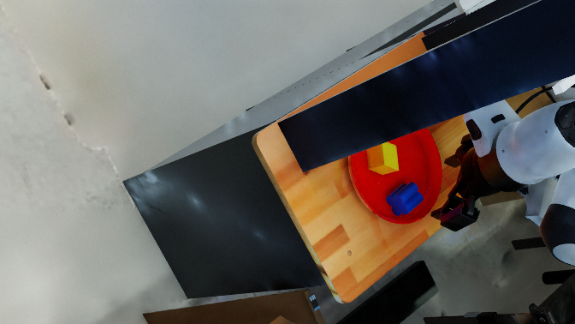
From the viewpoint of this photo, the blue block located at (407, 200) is 1.4 metres away.
